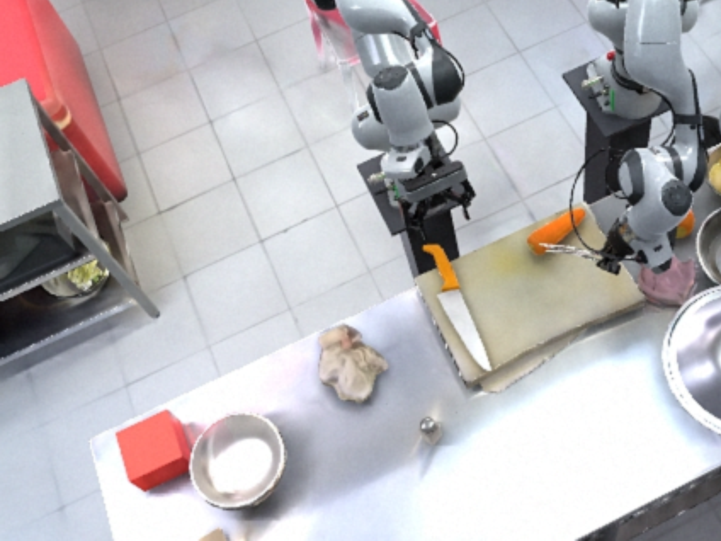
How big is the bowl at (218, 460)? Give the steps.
True size ≈ 21.0 cm
Edge pixels: (213, 505), (258, 415)
Size in the image = √((258 - 213)² + (505 - 415)²) = 101 px
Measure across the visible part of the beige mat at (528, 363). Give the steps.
True size ≈ 26.5 cm
Edge pixels: (484, 390), (582, 333)
Size in the image = √((582 - 484)² + (390 - 333)²) = 113 px
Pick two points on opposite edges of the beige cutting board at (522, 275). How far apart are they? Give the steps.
True size ≈ 29.3 cm
Edge pixels: (504, 236), (554, 342)
Size in the image = √((554 - 504)² + (342 - 236)²) = 117 px
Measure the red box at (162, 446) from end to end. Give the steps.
True size ≈ 14.4 cm
Edge pixels: (124, 463), (186, 437)
Size in the image = √((186 - 124)² + (463 - 437)²) = 67 px
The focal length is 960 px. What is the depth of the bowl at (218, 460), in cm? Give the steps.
Depth = focal length × true size / size in the image = 960 × 21.0 / 101 = 199.6 cm
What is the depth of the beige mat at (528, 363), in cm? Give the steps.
Depth = focal length × true size / size in the image = 960 × 26.5 / 113 = 225.1 cm
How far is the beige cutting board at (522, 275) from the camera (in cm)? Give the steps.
Depth = focal length × true size / size in the image = 960 × 29.3 / 117 = 240.4 cm
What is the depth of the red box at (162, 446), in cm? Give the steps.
Depth = focal length × true size / size in the image = 960 × 14.4 / 67 = 206.3 cm
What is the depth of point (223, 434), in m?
2.172
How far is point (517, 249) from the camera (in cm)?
232.2
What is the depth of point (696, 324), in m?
2.078
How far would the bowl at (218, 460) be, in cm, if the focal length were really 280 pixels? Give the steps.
Depth = focal length × true size / size in the image = 280 × 21.0 / 101 = 58.2 cm
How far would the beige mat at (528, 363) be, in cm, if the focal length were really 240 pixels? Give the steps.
Depth = focal length × true size / size in the image = 240 × 26.5 / 113 = 56.3 cm
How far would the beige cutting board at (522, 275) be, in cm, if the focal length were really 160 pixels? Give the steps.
Depth = focal length × true size / size in the image = 160 × 29.3 / 117 = 40.1 cm
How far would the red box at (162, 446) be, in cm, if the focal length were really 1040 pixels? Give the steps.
Depth = focal length × true size / size in the image = 1040 × 14.4 / 67 = 223.5 cm
